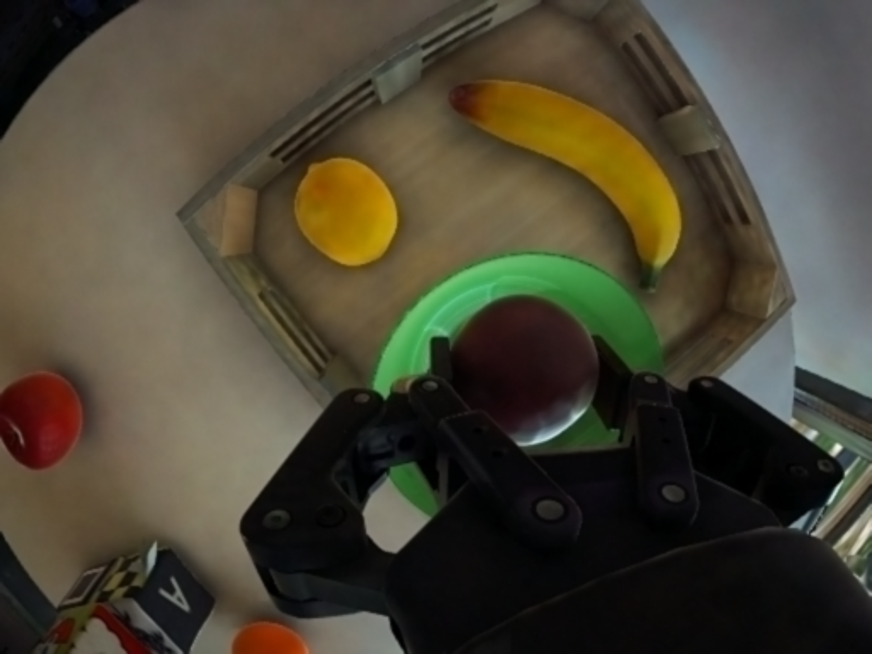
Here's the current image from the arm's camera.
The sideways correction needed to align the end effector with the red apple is 31.5 cm left.
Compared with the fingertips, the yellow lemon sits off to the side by 7.8 cm left.
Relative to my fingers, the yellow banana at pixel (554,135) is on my right.
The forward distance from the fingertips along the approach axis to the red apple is 4.4 cm.
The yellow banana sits 22.4 cm from the camera.
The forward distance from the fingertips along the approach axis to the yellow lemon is 6.2 cm.
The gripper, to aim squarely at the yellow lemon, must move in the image up.
